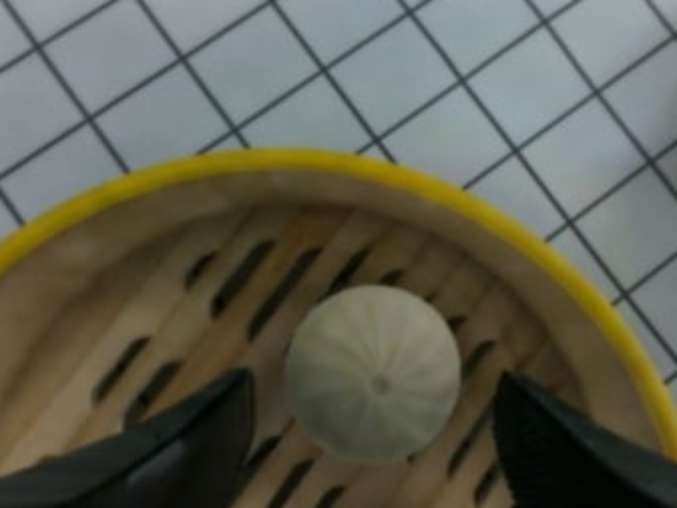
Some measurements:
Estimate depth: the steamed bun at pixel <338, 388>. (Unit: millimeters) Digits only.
93
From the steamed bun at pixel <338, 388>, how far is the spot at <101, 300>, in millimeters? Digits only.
95
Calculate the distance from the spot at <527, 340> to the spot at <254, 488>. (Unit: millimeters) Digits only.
107
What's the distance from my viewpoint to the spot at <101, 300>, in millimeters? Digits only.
140
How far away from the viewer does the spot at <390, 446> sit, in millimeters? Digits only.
94
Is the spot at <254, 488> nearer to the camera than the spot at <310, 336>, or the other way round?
spot at <310, 336>
